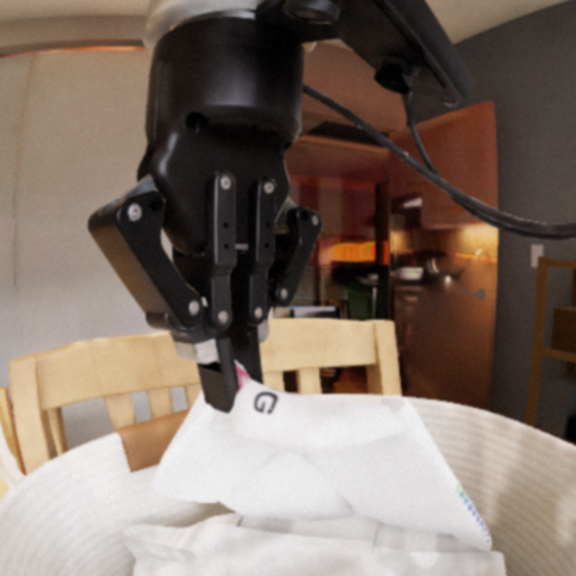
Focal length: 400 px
Q1. If I'm looking through this camera, how far away is point <290, 559>?
a: 22.3 centimetres
b: 38.1 centimetres
A1. a

Q2. farther from camera: point <262, 222> than point <569, 485>?
a: Yes
b: No
A2. b

Q3. Is the gap between the camera and point <264, 405> smaller than 9 centimetres?
a: No
b: Yes
A3. a

Q4. Based on this photo, what's the distance between point <262, 222> and point <550, 568>?
a: 33.1 centimetres
b: 50.9 centimetres
c: 14.0 centimetres
d: 21.6 centimetres
A4. a

Q5. How much extra depth does point <237, 318> have over point <195, 39>?
a: 4.8 centimetres
b: 2.5 centimetres
A5. a

Q6. How much distance lies between point <195, 39> and point <569, 485>, point to point?
a: 107.5 centimetres
b: 36.3 centimetres
c: 52.2 centimetres
d: 74.9 centimetres
A6. b

